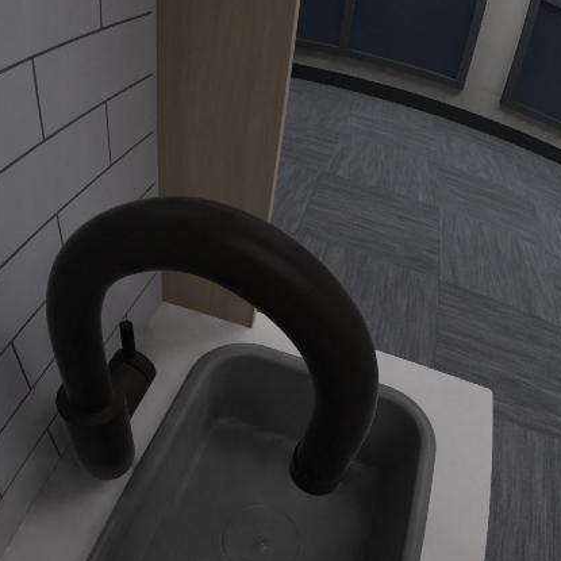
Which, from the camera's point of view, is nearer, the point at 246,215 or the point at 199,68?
the point at 246,215

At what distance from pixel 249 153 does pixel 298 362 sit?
15.1cm

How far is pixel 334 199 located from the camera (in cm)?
182.2

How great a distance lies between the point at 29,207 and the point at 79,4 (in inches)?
3.58

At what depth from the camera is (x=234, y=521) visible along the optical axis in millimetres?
309

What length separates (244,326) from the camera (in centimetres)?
36.8

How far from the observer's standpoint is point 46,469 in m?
0.243

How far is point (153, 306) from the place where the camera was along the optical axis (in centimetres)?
35.9

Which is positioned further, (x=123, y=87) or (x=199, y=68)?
(x=199, y=68)

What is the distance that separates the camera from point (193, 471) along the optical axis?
33.4 cm

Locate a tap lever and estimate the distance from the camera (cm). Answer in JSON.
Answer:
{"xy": [126, 337], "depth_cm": 25.0}

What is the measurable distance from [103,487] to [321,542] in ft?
0.530

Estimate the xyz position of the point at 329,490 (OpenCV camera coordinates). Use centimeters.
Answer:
(2.3, 9.0, 19.5)

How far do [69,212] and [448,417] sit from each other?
0.287 m

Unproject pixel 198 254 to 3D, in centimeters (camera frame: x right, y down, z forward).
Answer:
(-2.3, -0.7, 13.3)

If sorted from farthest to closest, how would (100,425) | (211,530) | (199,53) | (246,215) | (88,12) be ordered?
1. (211,530)
2. (199,53)
3. (100,425)
4. (88,12)
5. (246,215)

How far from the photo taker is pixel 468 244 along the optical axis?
5.769ft

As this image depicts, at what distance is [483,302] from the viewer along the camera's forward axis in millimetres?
1504
